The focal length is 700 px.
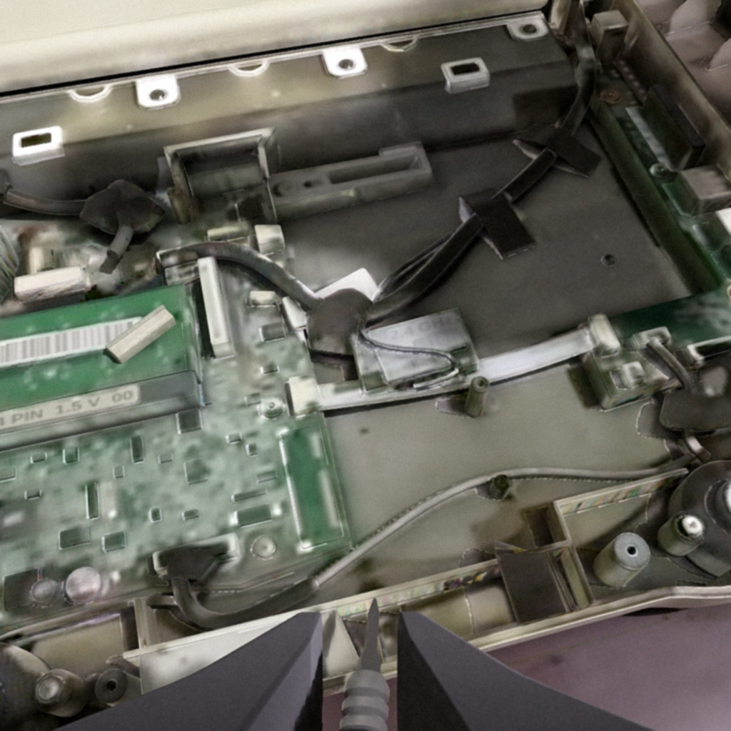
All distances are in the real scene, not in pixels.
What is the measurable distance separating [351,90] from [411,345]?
0.297 feet

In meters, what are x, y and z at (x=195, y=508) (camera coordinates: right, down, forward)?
(-0.039, 0.033, 0.161)

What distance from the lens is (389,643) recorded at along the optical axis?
0.496 ft

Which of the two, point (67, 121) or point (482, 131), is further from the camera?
point (482, 131)

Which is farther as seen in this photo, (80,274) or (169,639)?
(80,274)

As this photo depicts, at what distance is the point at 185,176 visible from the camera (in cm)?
21.5

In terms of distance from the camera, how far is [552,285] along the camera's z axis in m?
0.203

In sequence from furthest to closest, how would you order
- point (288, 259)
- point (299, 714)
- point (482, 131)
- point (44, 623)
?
1. point (482, 131)
2. point (288, 259)
3. point (44, 623)
4. point (299, 714)

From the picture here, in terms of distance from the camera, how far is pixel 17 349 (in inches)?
6.95

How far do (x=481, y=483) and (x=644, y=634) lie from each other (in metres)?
0.049

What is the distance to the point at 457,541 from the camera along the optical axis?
0.534 ft

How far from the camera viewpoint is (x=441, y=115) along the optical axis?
0.224m

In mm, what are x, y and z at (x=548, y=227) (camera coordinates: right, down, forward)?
(57, -43, 215)

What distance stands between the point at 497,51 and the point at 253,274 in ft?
0.366

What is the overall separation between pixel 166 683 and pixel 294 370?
0.257 ft

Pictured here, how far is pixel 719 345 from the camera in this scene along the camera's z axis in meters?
0.178

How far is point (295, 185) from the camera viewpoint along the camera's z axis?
0.216 meters
